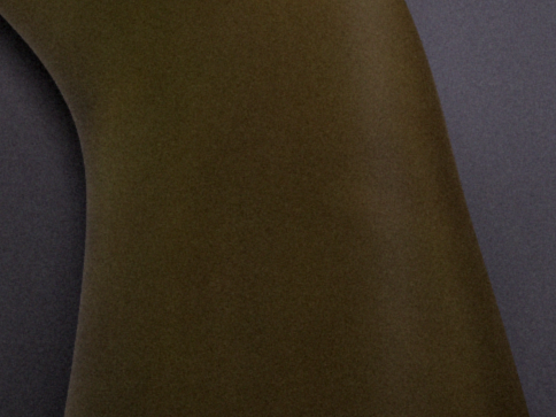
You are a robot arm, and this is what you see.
pixel <427, 9> depth (cm)	16
viewer distance to pixel <447, 49> (cm)	16
pixel <403, 200> depth (from camera) (cm)	8
